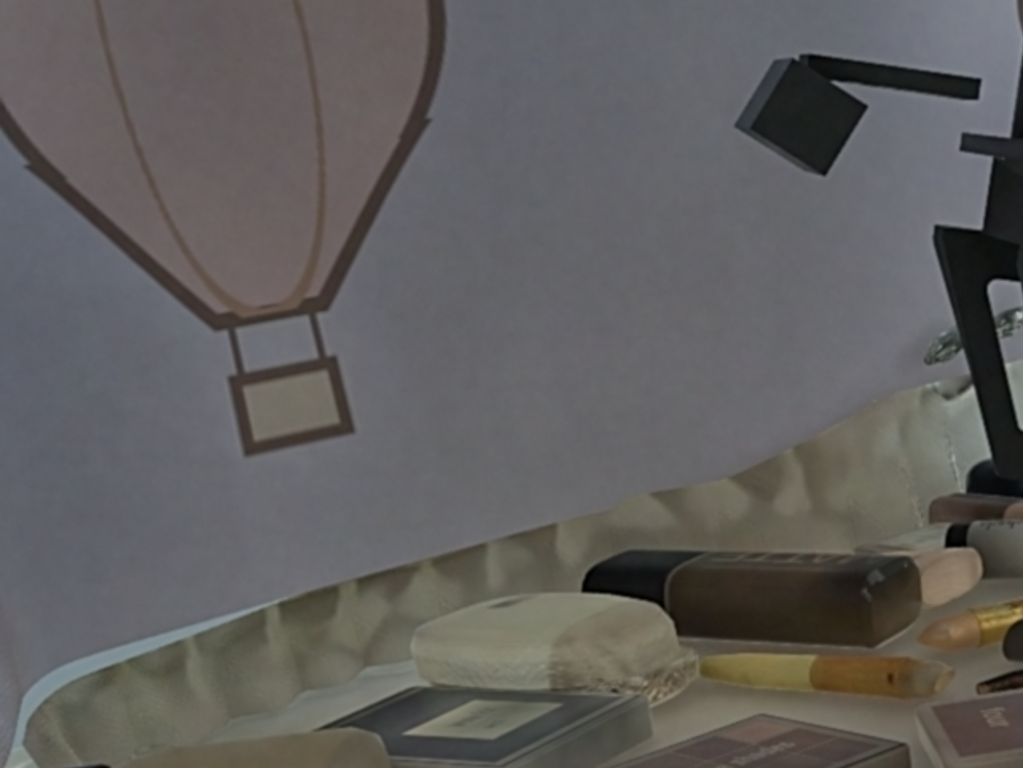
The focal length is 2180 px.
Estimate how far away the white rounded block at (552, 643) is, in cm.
72.4
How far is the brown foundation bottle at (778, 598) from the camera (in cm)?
76.9
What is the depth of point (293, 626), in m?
0.765
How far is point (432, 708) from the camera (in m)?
0.672
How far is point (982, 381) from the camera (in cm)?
65.8
